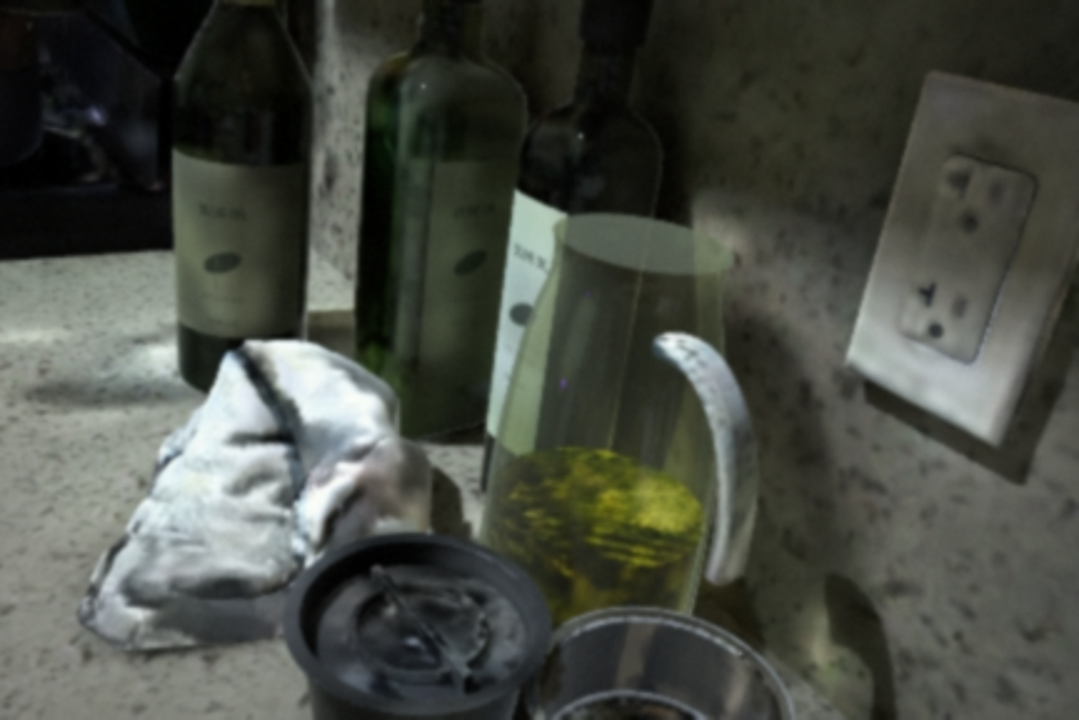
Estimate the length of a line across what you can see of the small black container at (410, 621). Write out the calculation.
Physical size ≈ 9.7 cm
Opposite edges: (282, 626), (551, 626)
Apparent size = 551 - 282 = 269 px
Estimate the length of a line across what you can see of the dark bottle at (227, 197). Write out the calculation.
Physical size ≈ 7.8 cm
Opposite edges: (172, 197), (311, 197)
Apparent size = 311 - 172 = 139 px
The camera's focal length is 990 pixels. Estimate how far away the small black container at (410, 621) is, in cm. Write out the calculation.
Distance = focal length × physical size / apparent size = 990 × 9.7 / 269 = 35.7 cm
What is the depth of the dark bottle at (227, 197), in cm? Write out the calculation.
Distance = focal length × physical size / apparent size = 990 × 7.8 / 139 = 55.6 cm
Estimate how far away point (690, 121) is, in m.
0.458
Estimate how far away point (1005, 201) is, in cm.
32.2
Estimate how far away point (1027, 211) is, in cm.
31.7
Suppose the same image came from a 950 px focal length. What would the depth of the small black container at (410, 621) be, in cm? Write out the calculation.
Distance = focal length × physical size / apparent size = 950 × 9.7 / 269 = 34.3 cm
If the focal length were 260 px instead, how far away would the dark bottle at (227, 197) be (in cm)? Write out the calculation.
Distance = focal length × physical size / apparent size = 260 × 7.8 / 139 = 14.6 cm
